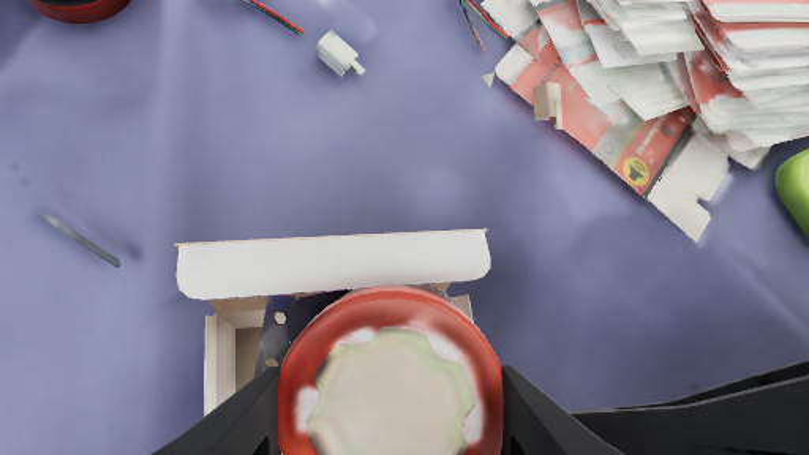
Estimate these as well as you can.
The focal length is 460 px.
Operator: Are my fingertips within 0.07 meters of the small pin near (100, 253)?
Robot: No
